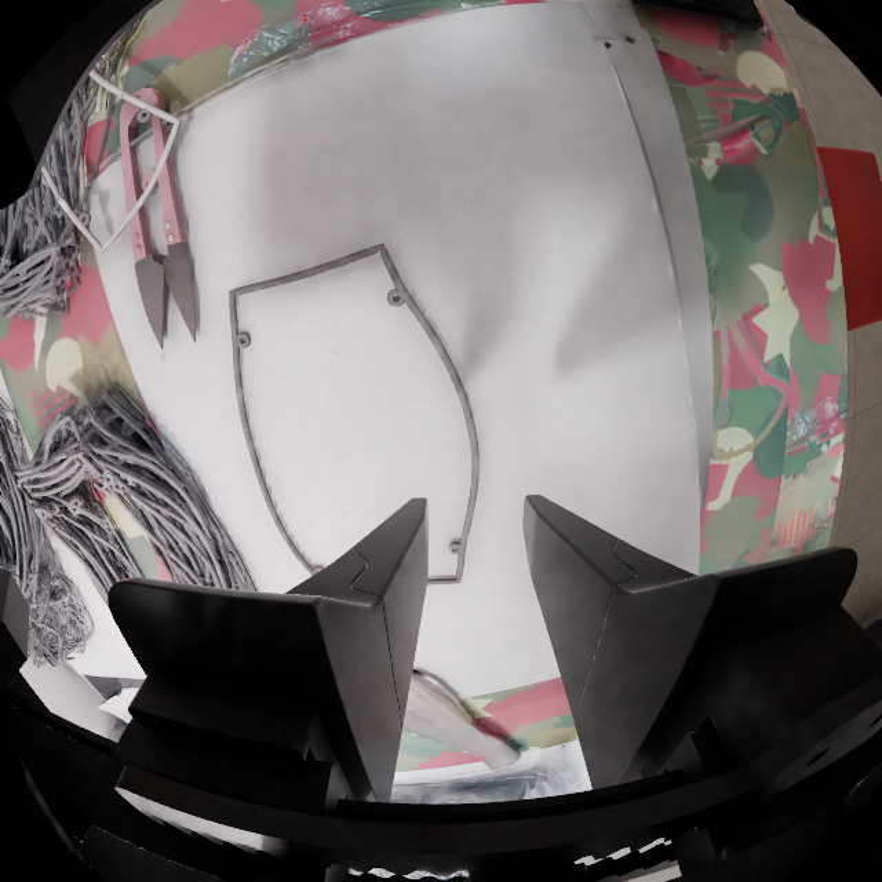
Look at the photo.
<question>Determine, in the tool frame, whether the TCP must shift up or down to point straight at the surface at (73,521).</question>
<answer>down</answer>
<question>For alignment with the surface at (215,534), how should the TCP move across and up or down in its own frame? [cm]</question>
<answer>left by 10.5 cm, down by 3.6 cm</answer>
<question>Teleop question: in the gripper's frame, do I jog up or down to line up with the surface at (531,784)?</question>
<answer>down</answer>
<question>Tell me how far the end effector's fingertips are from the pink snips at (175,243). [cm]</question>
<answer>13.8 cm</answer>
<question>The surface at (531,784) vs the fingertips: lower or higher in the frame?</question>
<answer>lower</answer>
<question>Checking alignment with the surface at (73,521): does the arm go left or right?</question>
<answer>left</answer>
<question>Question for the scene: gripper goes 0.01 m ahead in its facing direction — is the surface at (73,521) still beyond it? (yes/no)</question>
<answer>yes</answer>
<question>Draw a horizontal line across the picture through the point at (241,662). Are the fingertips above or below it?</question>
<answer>above</answer>
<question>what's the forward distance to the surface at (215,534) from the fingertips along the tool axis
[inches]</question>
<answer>1.6 in</answer>
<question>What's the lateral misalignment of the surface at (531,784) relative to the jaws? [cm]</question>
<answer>right by 5.3 cm</answer>
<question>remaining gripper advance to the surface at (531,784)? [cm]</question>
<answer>3.1 cm</answer>
